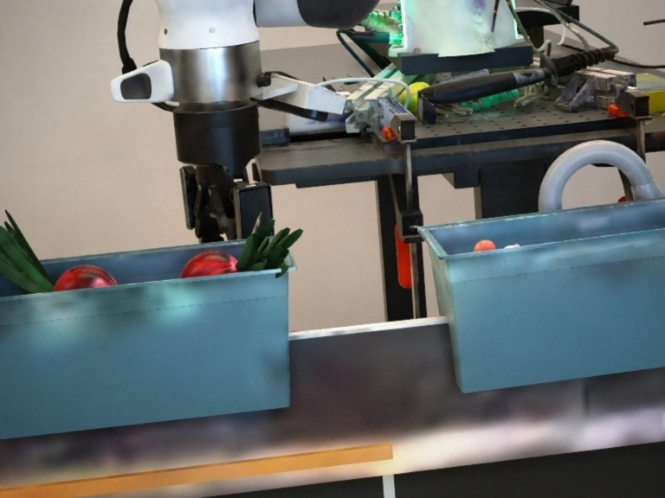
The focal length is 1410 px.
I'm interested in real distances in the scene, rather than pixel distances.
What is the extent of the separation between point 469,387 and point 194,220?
33.7 cm

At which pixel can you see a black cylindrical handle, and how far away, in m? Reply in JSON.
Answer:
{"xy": [512, 79], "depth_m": 1.679}

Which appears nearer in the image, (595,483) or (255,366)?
(255,366)

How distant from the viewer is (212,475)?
1.140 m

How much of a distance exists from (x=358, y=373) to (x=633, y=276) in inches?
9.11

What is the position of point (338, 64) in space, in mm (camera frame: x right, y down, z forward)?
(11, -315, 2397)

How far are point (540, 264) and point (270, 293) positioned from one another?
0.210 meters

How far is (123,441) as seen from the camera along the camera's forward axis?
1.131 m

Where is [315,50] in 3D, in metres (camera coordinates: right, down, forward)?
(-0.032, -0.371, 2.627)

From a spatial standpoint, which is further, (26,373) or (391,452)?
(391,452)

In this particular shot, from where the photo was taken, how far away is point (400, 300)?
272.7 centimetres

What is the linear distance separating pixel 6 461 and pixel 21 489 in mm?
26

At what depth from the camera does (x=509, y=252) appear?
108.4cm

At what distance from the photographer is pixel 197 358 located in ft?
3.568

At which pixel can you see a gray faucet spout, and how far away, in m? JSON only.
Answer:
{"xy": [623, 162], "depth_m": 1.187}

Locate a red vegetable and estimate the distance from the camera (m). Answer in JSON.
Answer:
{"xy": [249, 261], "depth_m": 1.076}

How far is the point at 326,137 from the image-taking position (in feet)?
5.562

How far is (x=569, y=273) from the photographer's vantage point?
1.096 meters

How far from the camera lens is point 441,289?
1.137 m

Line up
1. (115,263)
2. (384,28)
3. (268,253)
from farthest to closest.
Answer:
(384,28), (115,263), (268,253)
